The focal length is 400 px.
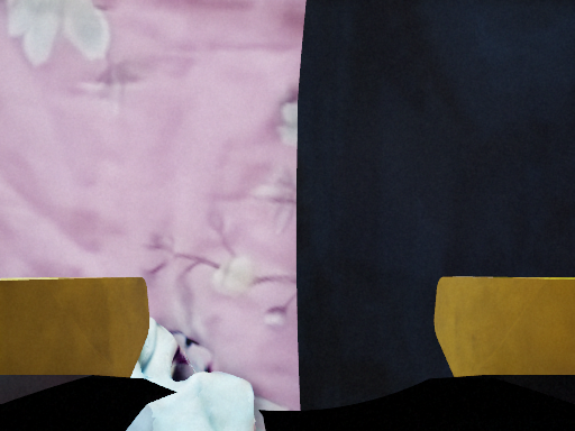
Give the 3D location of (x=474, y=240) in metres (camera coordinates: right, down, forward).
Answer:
(0.071, 0.010, 0.152)

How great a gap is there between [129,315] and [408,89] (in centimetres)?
11.5

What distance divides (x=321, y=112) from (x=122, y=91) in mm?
161

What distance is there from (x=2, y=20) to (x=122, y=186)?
148 millimetres

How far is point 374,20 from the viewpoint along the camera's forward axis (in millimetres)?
136

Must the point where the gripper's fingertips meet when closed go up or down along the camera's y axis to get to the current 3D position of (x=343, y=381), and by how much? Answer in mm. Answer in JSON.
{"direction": "down", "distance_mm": 46}

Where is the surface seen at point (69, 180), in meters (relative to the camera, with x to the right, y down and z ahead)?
(-0.145, -0.023, 0.265)

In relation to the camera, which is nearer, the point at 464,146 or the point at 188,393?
the point at 464,146

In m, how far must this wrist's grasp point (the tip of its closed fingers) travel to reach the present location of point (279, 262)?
0.126

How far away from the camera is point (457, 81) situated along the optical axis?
0.140 meters

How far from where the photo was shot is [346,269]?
0.153 metres

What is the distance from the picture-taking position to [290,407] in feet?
0.784

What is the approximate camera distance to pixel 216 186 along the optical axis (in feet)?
0.760

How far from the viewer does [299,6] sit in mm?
202

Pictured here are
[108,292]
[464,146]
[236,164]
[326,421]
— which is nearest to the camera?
[326,421]

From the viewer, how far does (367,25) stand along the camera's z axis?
0.137 m

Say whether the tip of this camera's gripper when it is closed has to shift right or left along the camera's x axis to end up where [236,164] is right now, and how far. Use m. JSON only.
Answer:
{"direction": "left", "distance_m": 0.030}

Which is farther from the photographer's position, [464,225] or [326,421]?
[464,225]

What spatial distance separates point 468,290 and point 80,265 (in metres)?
0.272

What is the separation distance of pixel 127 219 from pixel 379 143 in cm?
17.8

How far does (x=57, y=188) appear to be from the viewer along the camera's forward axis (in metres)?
0.269

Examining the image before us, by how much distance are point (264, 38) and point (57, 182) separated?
0.168m

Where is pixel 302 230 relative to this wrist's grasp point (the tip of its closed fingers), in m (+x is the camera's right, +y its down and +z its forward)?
(0.005, -0.016, 0.054)

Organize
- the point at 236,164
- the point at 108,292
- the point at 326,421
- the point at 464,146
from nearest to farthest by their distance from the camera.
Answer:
the point at 326,421, the point at 108,292, the point at 464,146, the point at 236,164

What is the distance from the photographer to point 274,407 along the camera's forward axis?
24.4cm

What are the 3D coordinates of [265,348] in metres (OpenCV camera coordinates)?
(-0.013, 0.078, 0.233)

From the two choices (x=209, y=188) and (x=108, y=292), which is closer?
(x=108, y=292)
